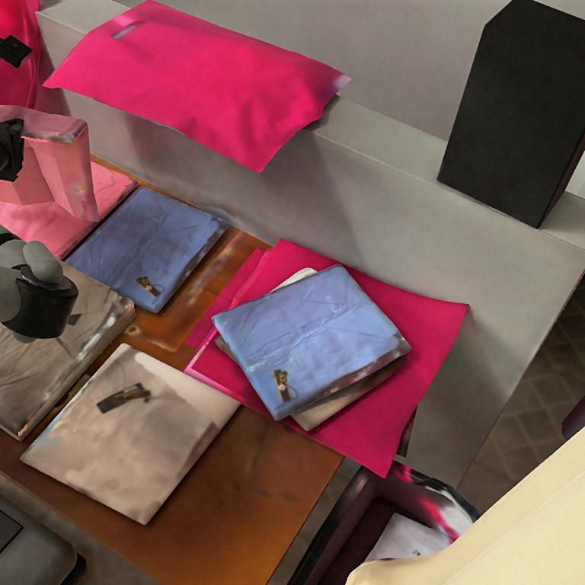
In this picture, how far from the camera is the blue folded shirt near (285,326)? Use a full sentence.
By my estimate, the blue folded shirt near (285,326) is 1.36 meters from the camera.
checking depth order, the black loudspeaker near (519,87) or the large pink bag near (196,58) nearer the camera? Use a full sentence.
Of the black loudspeaker near (519,87) and the large pink bag near (196,58), nearest the camera position is the black loudspeaker.
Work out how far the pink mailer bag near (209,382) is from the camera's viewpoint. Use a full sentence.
The range from the camera to the pink mailer bag near (209,382) is 1.32 meters.
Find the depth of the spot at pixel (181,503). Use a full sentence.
The range from the camera to the spot at pixel (181,503) is 1.17 meters.
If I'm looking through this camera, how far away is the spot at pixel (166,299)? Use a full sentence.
The distance between the lens and the spot at pixel (166,299) is 1.42 meters.
